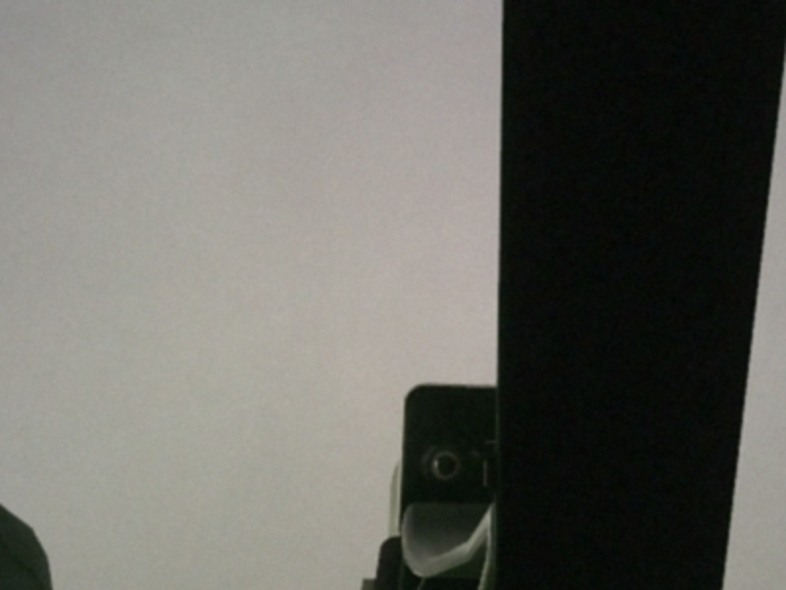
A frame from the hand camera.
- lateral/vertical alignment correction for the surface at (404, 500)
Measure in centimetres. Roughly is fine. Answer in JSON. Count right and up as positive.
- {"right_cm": -2, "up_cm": -13}
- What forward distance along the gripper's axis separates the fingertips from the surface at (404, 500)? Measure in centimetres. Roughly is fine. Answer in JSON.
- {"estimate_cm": 24}
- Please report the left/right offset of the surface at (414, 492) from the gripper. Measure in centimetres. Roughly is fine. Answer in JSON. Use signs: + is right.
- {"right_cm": -2}
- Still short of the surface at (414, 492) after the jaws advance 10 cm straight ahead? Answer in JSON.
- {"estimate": true}
